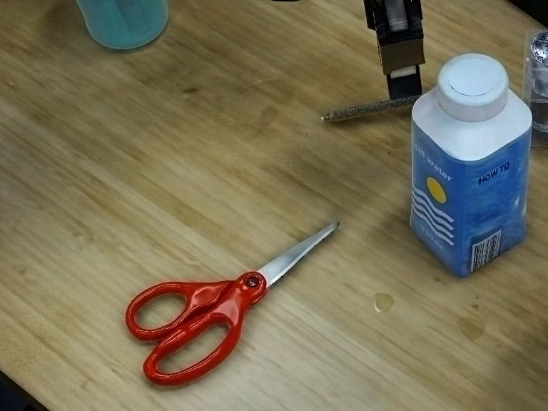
> How much deeper does the point at (508, 51) sit in the image than the point at (297, 332) in metres? Leave out the unit.
0.129
> If I drew a straight line from the point at (6, 110) to the point at (297, 332), how long would it be in metres? Leave out the unit.
0.292
> If I'm looking through this camera, how far away is the point at (437, 143) in metres? Leave out the unit.
0.785
> What depth would a depth sensor at the camera report for the point at (6, 110) in metres? Leave out the unit.
0.992
> Please tell me the depth of the point at (286, 122) as seen from the camera. (in metres) Leave out the unit.
0.960
> Quick one: depth of the point at (390, 231) in metres? Leave out the unit.
0.894
> What's the depth of the point at (165, 198) in this frame in metres? Leave out the unit.
0.929
